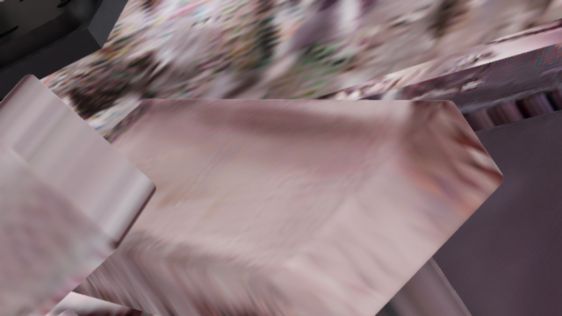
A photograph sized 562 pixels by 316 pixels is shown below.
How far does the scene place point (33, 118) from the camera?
1.331ft

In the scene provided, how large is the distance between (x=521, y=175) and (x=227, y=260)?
11.4 cm

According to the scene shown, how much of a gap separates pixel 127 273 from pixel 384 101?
85 mm

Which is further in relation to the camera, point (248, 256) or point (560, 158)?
point (560, 158)

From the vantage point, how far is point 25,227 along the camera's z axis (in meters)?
0.40

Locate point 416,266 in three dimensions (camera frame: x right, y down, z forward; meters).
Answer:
(0.031, 0.024, 0.376)

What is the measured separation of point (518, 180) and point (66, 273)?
5.15 inches

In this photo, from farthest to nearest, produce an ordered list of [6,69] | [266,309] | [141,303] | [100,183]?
[6,69] > [141,303] > [100,183] > [266,309]

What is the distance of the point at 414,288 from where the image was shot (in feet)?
1.30

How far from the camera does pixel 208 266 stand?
0.38 metres

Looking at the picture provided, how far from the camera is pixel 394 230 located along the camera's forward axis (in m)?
0.37

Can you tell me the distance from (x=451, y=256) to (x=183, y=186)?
7.4 centimetres

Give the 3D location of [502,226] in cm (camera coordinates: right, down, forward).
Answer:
(5.9, 1.8, 44.4)

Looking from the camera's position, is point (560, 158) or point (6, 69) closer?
point (560, 158)

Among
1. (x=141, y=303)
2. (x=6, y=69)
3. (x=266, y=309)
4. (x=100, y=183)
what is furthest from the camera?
(x=6, y=69)

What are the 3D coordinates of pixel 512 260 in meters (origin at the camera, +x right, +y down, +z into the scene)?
(0.059, 0.026, 0.428)

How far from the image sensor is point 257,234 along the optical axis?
0.38m

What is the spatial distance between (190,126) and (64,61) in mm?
322

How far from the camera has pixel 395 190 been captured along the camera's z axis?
37.2cm

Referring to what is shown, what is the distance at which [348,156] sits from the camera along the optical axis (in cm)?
38.7

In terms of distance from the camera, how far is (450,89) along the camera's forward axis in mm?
514

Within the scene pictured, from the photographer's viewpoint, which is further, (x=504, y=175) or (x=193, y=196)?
(x=504, y=175)

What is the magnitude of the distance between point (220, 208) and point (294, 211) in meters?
0.03
